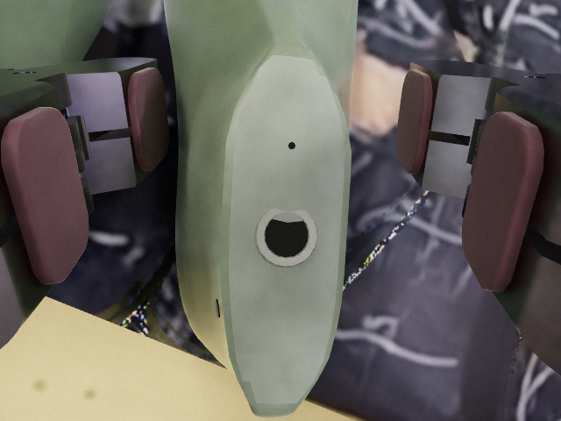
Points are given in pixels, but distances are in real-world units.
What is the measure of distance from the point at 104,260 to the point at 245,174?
4.56 inches

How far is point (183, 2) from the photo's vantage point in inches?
5.71

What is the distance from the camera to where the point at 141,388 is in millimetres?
191

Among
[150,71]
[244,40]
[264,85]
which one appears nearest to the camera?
[264,85]

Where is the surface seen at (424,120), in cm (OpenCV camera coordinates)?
(4.1, -2.5, 11.6)

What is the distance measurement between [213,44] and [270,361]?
3.58 inches

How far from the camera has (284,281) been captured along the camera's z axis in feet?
0.302

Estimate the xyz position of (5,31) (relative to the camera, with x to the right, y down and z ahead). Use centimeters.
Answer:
(-8.8, -5.7, 13.1)

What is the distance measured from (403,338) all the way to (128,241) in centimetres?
13.5

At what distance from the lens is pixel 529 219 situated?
63mm

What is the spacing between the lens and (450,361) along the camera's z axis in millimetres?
198

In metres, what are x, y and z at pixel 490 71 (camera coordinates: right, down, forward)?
(0.059, -0.039, 0.116)

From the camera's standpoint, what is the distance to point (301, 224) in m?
0.091

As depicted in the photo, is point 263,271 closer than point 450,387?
Yes

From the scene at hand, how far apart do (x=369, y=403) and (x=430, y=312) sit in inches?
2.03

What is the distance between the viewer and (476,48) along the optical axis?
0.680 ft

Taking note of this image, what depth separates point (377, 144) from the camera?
0.197 meters

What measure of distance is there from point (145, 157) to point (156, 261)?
0.229ft

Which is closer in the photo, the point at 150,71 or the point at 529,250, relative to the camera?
the point at 529,250

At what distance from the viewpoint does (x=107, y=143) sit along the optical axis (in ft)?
0.375

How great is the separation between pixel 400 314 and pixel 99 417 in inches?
5.80

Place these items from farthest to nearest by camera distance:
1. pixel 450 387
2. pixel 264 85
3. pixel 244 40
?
pixel 450 387 > pixel 244 40 > pixel 264 85

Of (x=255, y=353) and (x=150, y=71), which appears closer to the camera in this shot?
(x=255, y=353)
